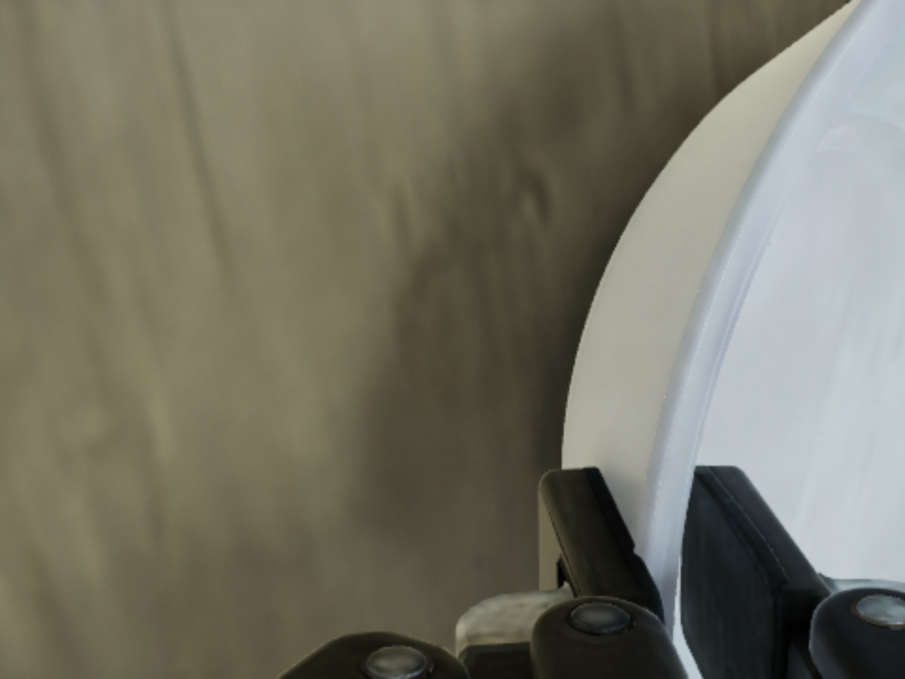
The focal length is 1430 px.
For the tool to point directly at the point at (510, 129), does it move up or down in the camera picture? up
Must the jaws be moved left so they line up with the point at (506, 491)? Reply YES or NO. YES
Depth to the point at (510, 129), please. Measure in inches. 7.1 inches
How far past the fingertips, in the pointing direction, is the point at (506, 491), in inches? 0.9 inches
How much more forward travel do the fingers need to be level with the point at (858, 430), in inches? 2.4 inches
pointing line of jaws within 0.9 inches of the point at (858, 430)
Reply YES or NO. NO
